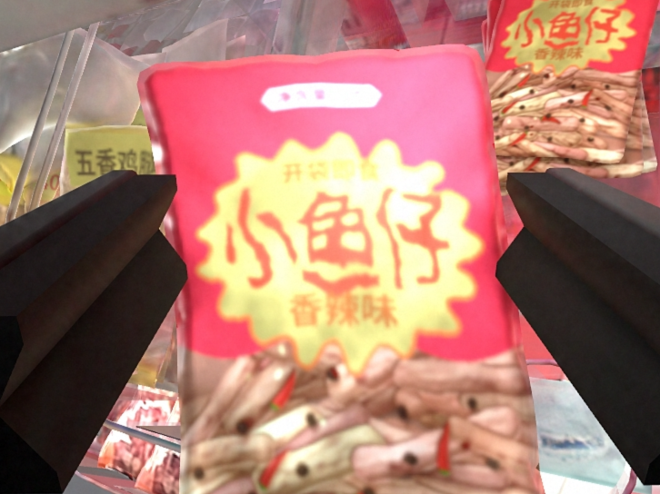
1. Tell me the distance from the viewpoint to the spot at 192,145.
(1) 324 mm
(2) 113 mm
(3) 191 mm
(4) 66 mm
(2)
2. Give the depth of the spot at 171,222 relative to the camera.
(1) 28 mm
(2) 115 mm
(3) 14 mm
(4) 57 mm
(2)
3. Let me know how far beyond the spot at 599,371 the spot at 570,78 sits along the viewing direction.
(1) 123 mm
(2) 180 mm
(2)
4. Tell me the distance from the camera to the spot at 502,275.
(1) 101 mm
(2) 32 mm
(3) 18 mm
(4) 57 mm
(1)
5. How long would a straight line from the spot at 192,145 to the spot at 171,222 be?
18 mm.
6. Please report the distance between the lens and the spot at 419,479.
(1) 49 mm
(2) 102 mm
(2)
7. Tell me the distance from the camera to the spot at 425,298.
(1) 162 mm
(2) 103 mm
(2)
